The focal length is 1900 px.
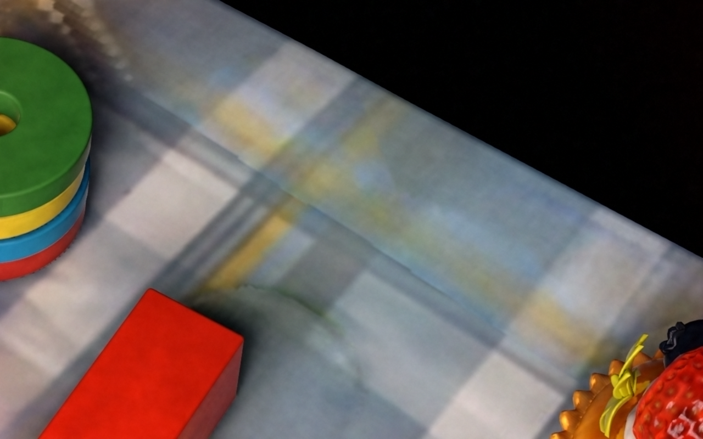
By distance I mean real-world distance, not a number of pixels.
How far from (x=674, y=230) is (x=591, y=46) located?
0.141 meters

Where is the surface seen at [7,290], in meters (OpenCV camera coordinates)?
(-0.077, 0.016, 0.428)

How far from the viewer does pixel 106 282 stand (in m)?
0.432

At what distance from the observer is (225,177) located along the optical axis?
17.84 inches

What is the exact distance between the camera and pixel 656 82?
1.164m

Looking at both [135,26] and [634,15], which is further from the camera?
[634,15]

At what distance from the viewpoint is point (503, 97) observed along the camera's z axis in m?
0.914

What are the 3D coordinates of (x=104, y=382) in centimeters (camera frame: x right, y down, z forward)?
(-5.0, 3.3, 38.8)

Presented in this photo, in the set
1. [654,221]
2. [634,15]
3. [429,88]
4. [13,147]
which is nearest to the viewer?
[13,147]

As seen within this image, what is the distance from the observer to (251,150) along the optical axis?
458 mm

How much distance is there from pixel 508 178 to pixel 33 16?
4.91 inches

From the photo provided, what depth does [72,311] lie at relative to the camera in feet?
1.400

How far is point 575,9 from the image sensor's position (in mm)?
1190

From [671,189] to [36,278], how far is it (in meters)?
0.735

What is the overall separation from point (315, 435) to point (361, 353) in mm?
24

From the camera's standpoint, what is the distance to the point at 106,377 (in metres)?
0.388

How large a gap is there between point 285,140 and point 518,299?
0.227 feet

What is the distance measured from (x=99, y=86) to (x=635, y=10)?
0.776 m

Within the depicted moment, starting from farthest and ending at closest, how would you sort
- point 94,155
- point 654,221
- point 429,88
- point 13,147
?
point 654,221 → point 429,88 → point 94,155 → point 13,147

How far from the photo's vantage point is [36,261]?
0.428 metres

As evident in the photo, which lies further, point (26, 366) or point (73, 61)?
point (73, 61)

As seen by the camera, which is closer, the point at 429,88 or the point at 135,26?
the point at 135,26

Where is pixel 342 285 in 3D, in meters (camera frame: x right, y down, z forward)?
(-0.002, 0.015, 0.440)
